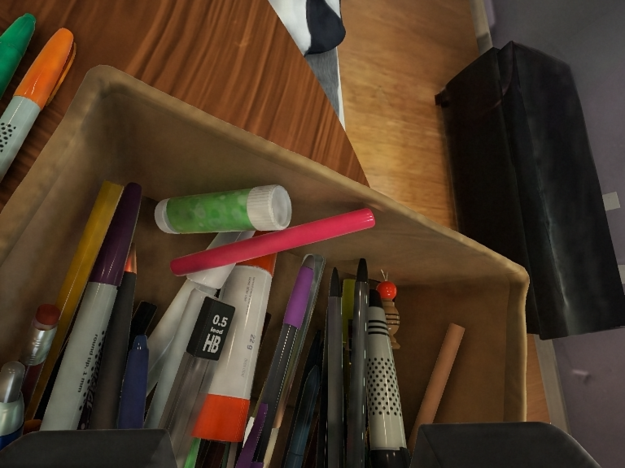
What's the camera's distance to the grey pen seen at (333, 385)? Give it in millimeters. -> 181
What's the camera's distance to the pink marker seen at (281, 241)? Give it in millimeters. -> 146
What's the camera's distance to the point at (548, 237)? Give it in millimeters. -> 1223
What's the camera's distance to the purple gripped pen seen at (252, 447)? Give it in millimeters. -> 147
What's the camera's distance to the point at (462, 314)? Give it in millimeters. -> 192
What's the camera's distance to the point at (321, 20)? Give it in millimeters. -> 876
